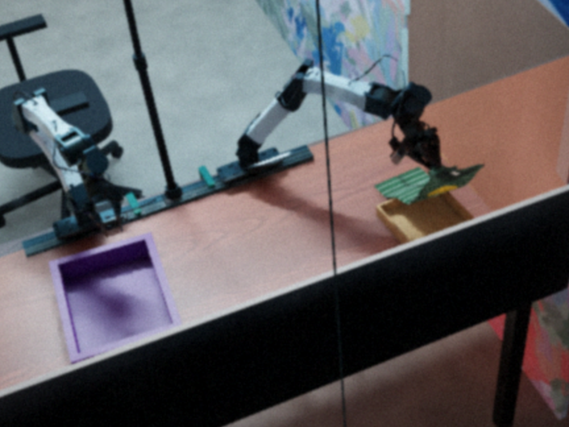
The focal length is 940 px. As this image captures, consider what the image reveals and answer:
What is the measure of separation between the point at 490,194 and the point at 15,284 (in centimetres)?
137.3

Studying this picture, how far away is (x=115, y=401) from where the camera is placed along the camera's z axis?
2.085 m

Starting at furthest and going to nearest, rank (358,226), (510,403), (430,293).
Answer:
1. (510,403)
2. (358,226)
3. (430,293)

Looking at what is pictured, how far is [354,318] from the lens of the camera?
222.7 cm

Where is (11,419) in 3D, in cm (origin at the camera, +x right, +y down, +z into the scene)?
(-56.7, 42.9, 199.4)

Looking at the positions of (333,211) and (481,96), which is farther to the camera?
(333,211)

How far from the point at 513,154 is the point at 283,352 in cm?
83.0

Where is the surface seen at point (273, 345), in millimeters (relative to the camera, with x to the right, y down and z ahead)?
(-25, 304, 2175)

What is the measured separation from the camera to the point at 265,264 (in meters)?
2.659

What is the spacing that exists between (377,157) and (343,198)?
21.0cm

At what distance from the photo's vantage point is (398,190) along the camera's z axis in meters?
2.797

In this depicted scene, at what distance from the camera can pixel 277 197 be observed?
2851 millimetres

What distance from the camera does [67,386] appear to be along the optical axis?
6.547 feet

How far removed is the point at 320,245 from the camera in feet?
8.833

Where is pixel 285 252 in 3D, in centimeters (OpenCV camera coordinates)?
(0.2, 11.0, 268.5)

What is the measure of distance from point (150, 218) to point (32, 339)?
51.1 centimetres

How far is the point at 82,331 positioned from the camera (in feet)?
8.319

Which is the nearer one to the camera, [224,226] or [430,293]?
[430,293]

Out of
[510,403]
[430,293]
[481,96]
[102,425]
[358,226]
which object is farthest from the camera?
[510,403]

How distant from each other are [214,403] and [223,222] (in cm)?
70.3

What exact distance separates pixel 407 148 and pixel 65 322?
1.005 m

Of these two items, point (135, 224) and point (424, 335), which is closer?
point (424, 335)

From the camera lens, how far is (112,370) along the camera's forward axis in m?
2.017
